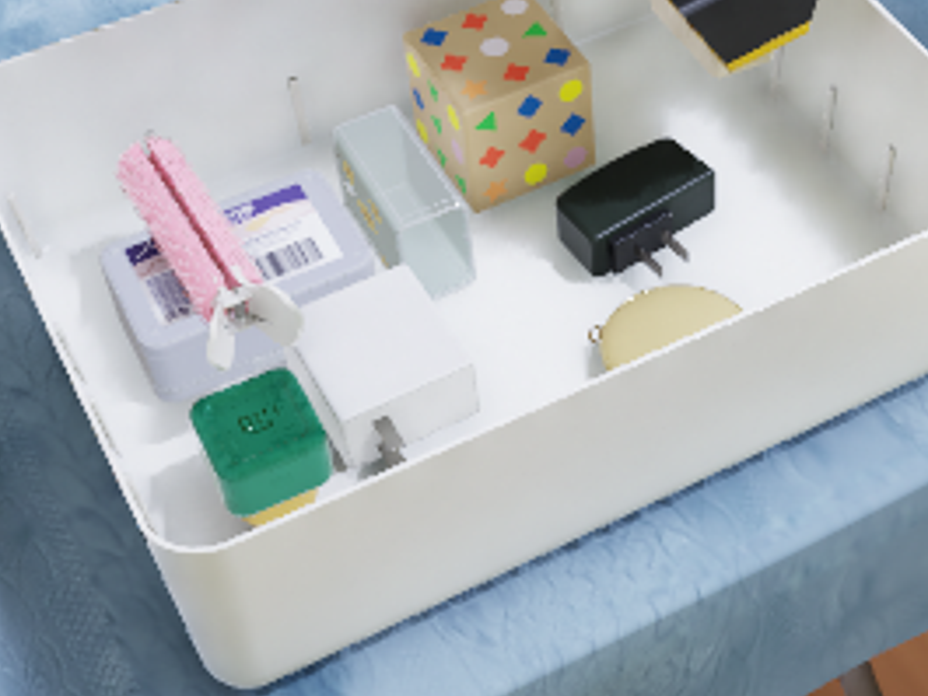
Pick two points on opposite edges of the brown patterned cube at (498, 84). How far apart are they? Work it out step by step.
Physical size ≈ 7.7 cm
Edge pixels: (469, 9), (538, 188)
Size in the image = √((538 - 469)² + (188 - 9)²) = 192 px
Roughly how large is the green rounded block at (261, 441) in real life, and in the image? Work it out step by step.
Physical size ≈ 4.3 cm
Edge pixels: (238, 385), (287, 500)
Size in the image = √((287 - 238)² + (500 - 385)²) = 125 px
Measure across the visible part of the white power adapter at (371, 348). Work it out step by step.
Physical size ≈ 6.3 cm
Edge pixels: (336, 290), (424, 437)
Size in the image = √((424 - 336)² + (437 - 290)²) = 171 px
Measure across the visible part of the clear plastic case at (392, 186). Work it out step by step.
Physical size ≈ 7.8 cm
Edge pixels: (349, 122), (461, 290)
Size in the image = √((461 - 349)² + (290 - 122)²) = 202 px
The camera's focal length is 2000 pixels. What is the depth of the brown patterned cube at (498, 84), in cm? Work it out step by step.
Distance from the camera = focal length × physical size / size in the image = 2000 × 7.7 / 192 = 80.2 cm
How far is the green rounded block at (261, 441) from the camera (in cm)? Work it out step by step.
Distance from the camera = focal length × physical size / size in the image = 2000 × 4.3 / 125 = 68.8 cm
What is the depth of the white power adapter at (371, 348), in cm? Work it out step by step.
Distance from the camera = focal length × physical size / size in the image = 2000 × 6.3 / 171 = 73.7 cm
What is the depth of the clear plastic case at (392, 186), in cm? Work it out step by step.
Distance from the camera = focal length × physical size / size in the image = 2000 × 7.8 / 202 = 77.2 cm
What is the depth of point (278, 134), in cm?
81.9
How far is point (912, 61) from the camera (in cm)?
73.0
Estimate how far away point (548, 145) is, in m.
0.790
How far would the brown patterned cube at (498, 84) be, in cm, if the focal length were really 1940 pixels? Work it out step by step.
Distance from the camera = focal length × physical size / size in the image = 1940 × 7.7 / 192 = 77.8 cm
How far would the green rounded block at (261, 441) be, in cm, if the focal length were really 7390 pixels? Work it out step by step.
Distance from the camera = focal length × physical size / size in the image = 7390 × 4.3 / 125 = 254.2 cm
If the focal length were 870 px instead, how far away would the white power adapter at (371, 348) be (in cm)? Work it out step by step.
Distance from the camera = focal length × physical size / size in the image = 870 × 6.3 / 171 = 32.1 cm
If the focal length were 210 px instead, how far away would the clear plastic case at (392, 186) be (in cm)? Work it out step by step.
Distance from the camera = focal length × physical size / size in the image = 210 × 7.8 / 202 = 8.1 cm
